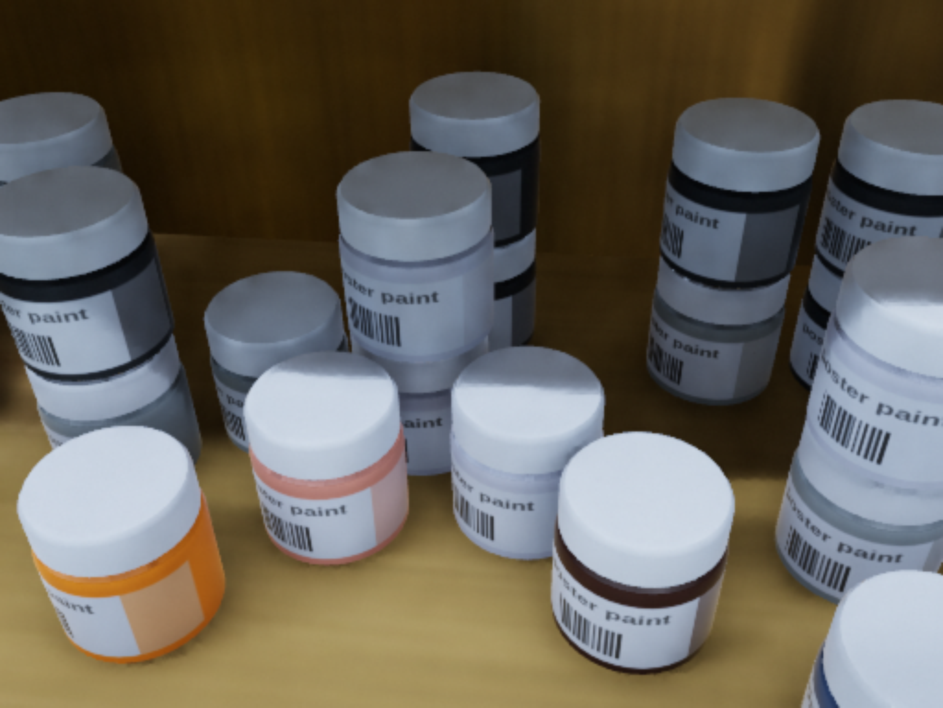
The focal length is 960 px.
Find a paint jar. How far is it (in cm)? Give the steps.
Location: (58, 345)
Edge pixels: (15, 337), (167, 290)
Apparent span = sqrt((167 - 15)**2 + (337 - 290)**2) = 159 px
Actual span ~ 4.6 cm
Distance from the camera = focal length * actual span / apparent span = 960 * 4.6 / 159 = 27.8 cm
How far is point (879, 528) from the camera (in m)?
0.265
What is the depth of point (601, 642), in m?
0.265
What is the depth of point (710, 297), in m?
0.334
